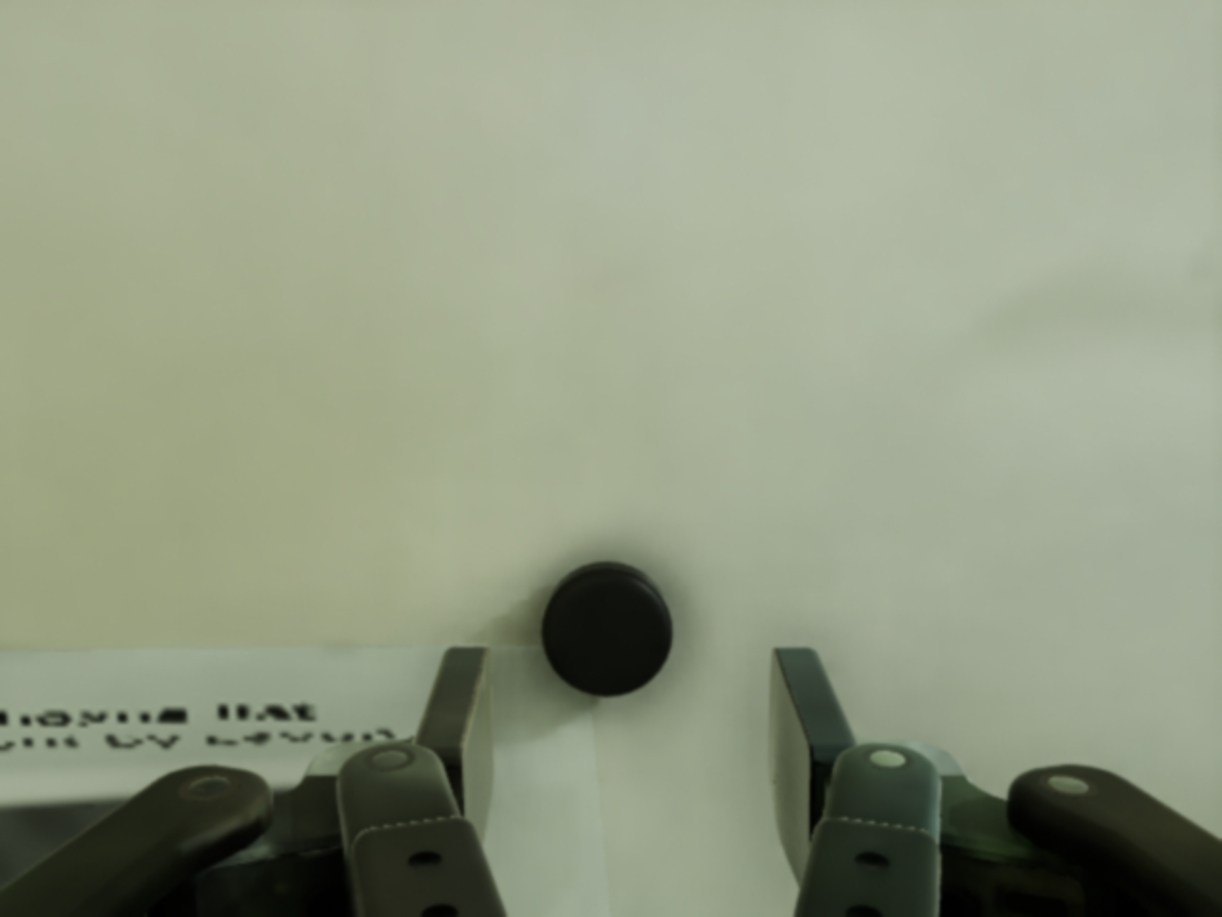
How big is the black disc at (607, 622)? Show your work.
Physical size ≈ 2.2 cm
Opposite edges: (607, 561), (607, 697)
Size in pixels = 697 - 561 = 136 px
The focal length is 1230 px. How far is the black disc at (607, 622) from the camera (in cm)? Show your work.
Distance from the camera = focal length * physical size / size in pixels = 1230 * 2.2 / 136 = 19.9 cm
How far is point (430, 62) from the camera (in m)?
0.19
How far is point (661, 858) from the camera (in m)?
0.22
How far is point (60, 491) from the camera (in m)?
0.20
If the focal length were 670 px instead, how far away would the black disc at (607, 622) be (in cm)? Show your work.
Distance from the camera = focal length * physical size / size in pixels = 670 * 2.2 / 136 = 10.8 cm
